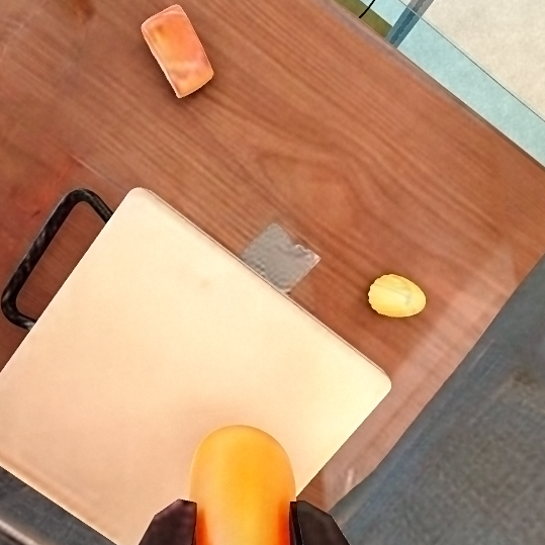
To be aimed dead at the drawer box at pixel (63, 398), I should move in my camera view up.
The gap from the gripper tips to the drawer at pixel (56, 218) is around 0.190 m.
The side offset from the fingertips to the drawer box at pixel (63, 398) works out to 0.080 m to the left.
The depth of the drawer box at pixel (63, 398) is 0.136 m.
